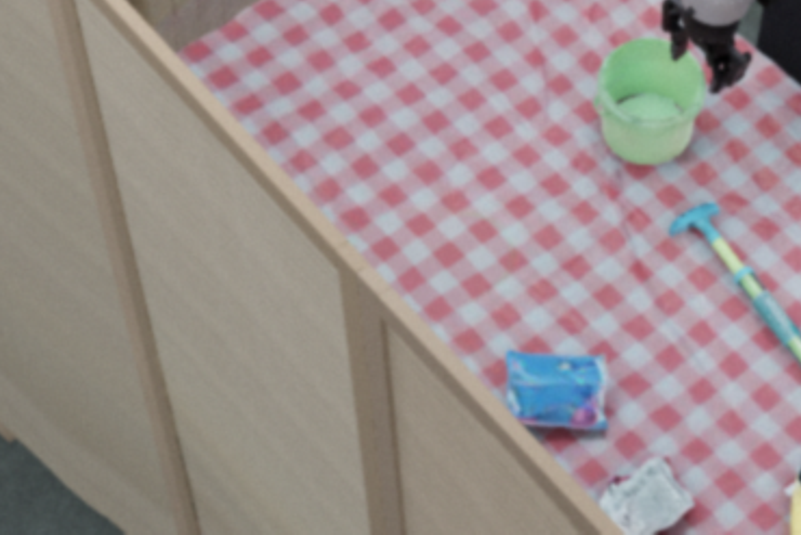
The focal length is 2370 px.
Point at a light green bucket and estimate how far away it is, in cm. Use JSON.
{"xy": [648, 124], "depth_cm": 315.7}
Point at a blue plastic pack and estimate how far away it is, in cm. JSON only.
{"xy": [546, 403], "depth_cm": 296.3}
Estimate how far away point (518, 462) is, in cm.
195.3
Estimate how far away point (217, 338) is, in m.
2.606
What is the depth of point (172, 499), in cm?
330.7
